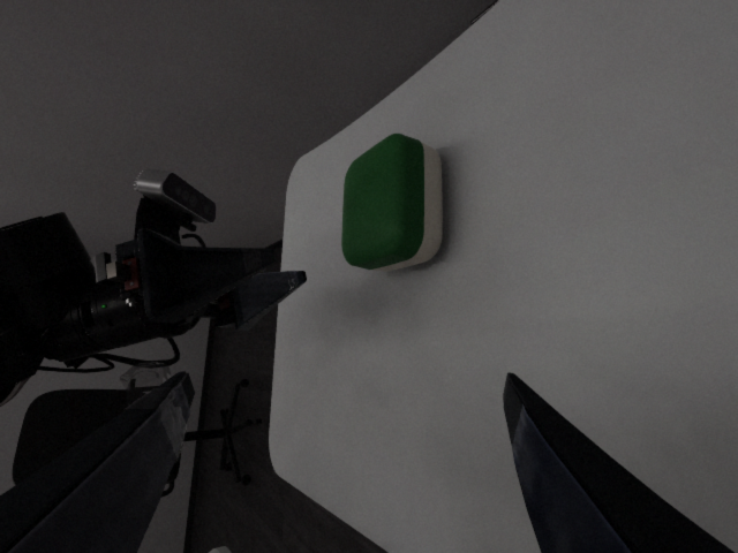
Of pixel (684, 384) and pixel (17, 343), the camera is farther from pixel (17, 343).
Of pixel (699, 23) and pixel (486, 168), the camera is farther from pixel (486, 168).
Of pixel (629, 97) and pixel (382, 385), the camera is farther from pixel (382, 385).
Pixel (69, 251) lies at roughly eleven inches from the camera.
